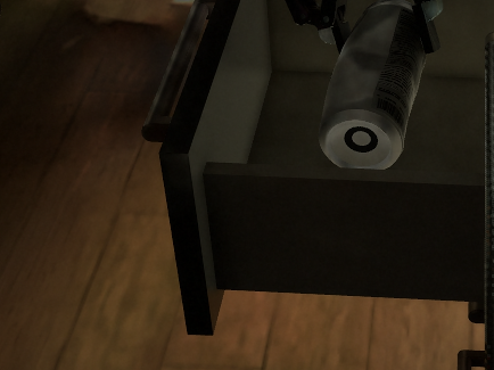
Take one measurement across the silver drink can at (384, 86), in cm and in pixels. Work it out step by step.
Physical size ≈ 6.1 cm
Opposite edges: (332, 73), (416, 95)
Size in pixels = √((416 - 332)² + (95 - 73)²) = 87 px
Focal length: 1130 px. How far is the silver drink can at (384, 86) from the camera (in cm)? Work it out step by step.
Depth = focal length × physical size / size in pixels = 1130 × 6.1 / 87 = 79.2 cm
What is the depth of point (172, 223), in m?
0.70
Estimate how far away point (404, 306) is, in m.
1.56
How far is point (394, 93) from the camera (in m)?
0.76
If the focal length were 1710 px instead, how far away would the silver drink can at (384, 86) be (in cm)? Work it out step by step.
Depth = focal length × physical size / size in pixels = 1710 × 6.1 / 87 = 119.9 cm
